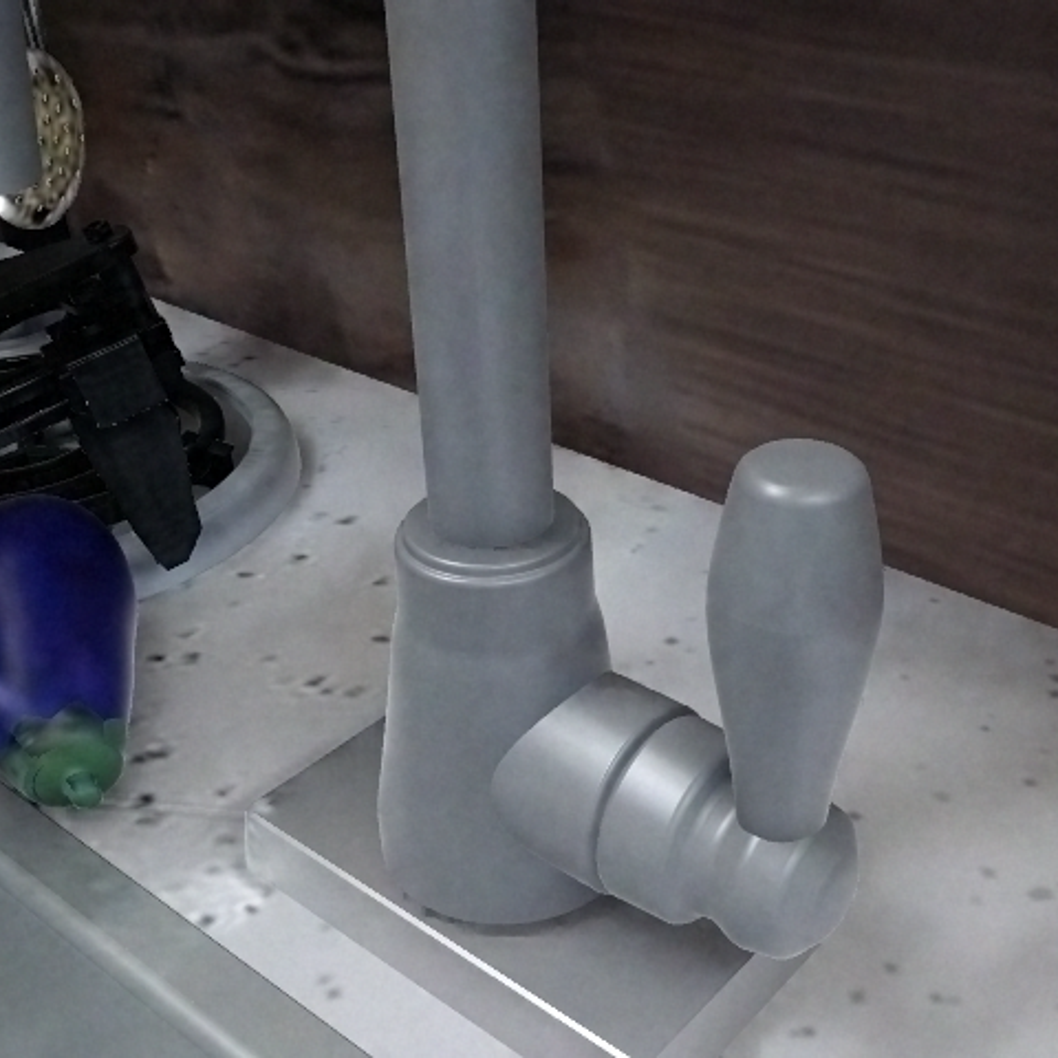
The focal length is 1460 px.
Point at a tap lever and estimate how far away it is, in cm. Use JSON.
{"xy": [816, 638], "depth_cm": 17.3}
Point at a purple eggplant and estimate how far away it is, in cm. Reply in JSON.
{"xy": [54, 732], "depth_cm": 26.0}
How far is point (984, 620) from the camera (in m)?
0.323
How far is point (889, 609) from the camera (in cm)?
32.8
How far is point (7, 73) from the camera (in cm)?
21.0
